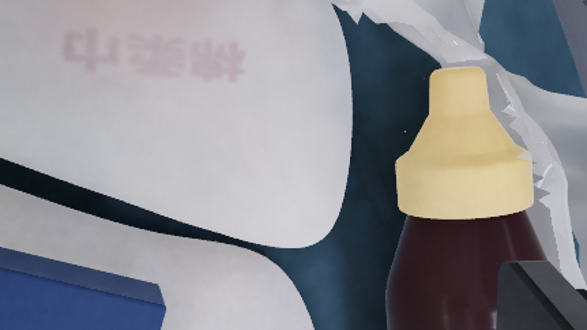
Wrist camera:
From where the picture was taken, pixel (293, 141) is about 277 millimeters away.
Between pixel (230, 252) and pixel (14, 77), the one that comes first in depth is pixel (14, 77).
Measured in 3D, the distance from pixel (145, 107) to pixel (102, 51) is 20 millimeters.
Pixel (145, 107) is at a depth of 255 millimeters.
